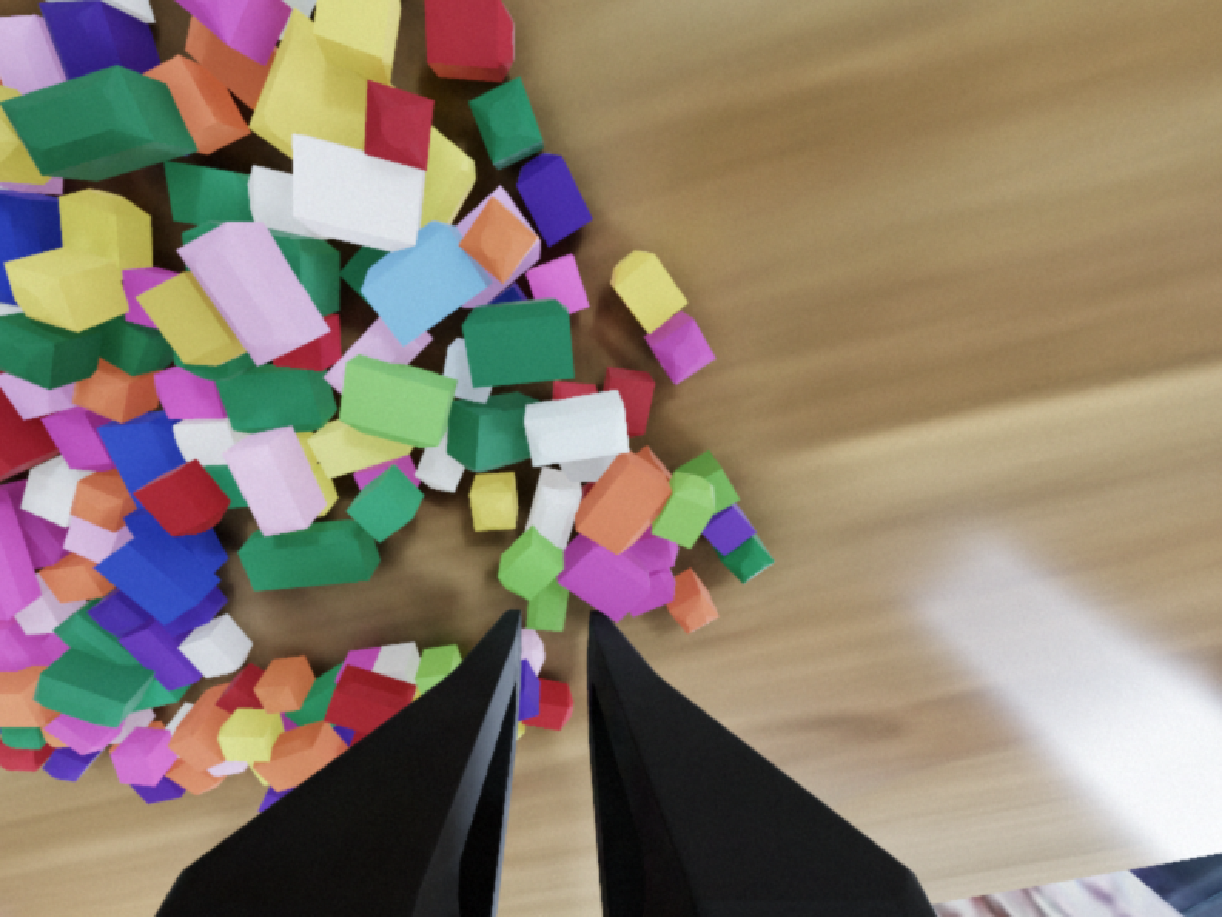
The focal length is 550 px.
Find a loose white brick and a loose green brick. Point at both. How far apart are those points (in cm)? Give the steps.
Loose white brick: pixel (344, 185), depth ≈ 7.3 cm
Loose green brick: pixel (517, 352), depth ≈ 8.4 cm
Offset across the image ≈ 3.0 cm
Depth offset = 8.4 − 7.3 = 1.1 cm
Distance = √(offset across the image² + depth offset²) = √(3.0² + 1.1²) = 3.2 cm
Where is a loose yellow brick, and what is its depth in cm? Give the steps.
Location: (54, 275)
Opposite edges: (56, 249), (79, 331)
Size in pixels = √((79 − 56)² + (331 − 249)²) = 85 px
True size ≈ 1.3 cm
Distance = focal length × true size ÷ size in pixels = 550 × 1.3 ÷ 85 = 8.4 cm
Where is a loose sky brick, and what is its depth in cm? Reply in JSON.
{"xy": [433, 272], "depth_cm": 8.0}
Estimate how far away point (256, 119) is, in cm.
7.6
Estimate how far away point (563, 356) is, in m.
0.084
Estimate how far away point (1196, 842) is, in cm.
17.8
